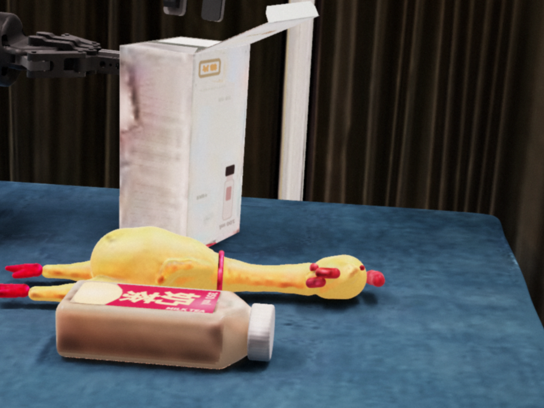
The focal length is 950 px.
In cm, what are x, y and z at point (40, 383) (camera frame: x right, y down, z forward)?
(-16.6, 12.9, 68.7)

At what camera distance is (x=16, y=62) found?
0.949 metres

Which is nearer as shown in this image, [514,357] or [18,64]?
[514,357]

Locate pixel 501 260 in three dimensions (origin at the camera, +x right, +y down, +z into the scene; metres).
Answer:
(0.234, 0.058, 0.970)

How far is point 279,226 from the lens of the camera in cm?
104.5

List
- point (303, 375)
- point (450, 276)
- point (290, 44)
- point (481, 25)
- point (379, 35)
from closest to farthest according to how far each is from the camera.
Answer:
point (303, 375), point (450, 276), point (481, 25), point (379, 35), point (290, 44)

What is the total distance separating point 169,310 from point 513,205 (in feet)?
1.884

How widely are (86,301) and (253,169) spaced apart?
71.3 centimetres

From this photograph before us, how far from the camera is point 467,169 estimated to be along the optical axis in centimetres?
118.4

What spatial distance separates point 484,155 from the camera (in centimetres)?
116.2

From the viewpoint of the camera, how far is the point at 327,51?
132.6 cm

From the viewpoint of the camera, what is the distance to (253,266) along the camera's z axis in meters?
0.840

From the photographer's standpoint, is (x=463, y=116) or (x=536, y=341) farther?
(x=463, y=116)

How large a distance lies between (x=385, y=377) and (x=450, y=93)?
0.554 meters

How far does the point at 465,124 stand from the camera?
1175mm

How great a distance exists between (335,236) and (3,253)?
0.343 m

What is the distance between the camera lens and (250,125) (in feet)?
4.567
